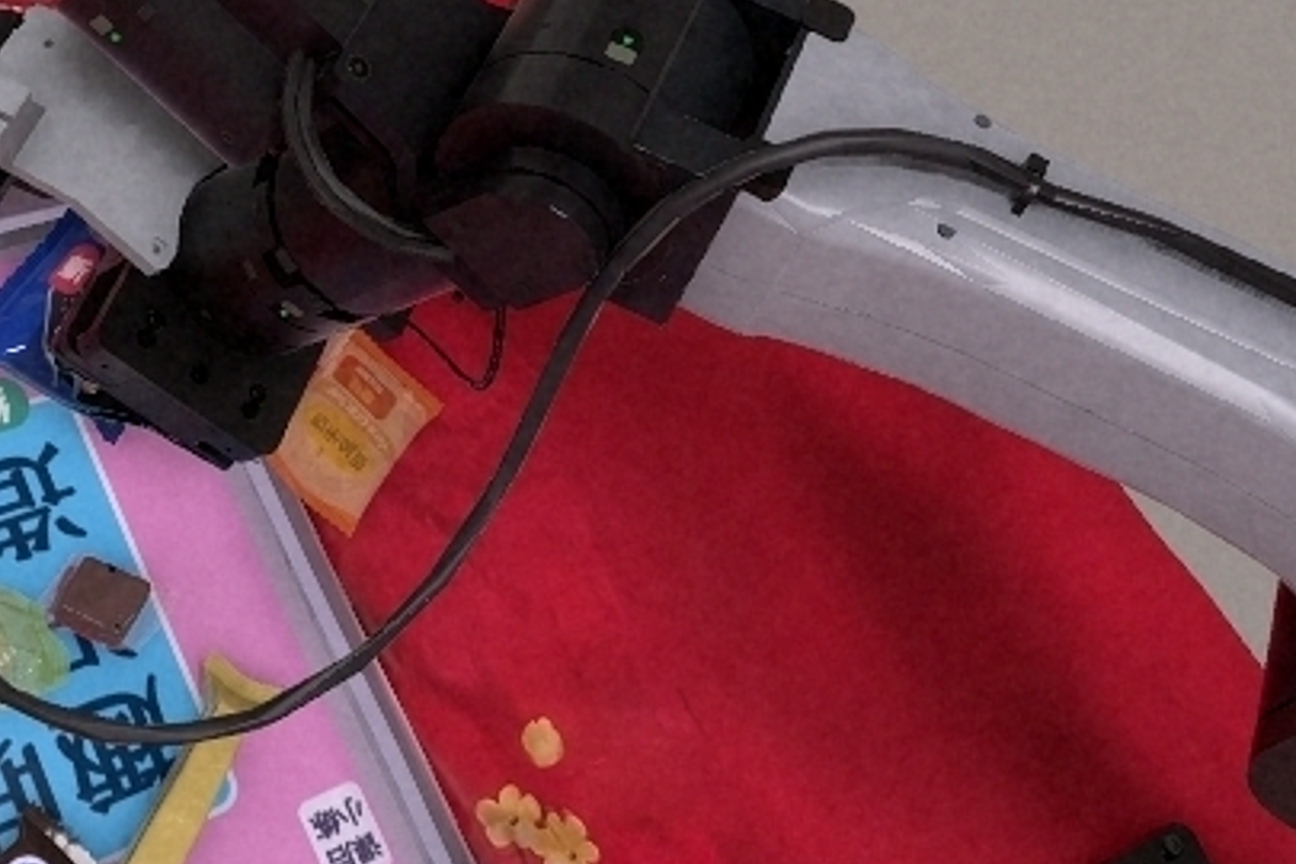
the dark brown wrapped candy at (100, 609) real width (cm): 3
the dark brown wrapped candy at (100, 609) long side (cm): 4
depth to the yellow wrapped bar at (193, 782) (cm): 57
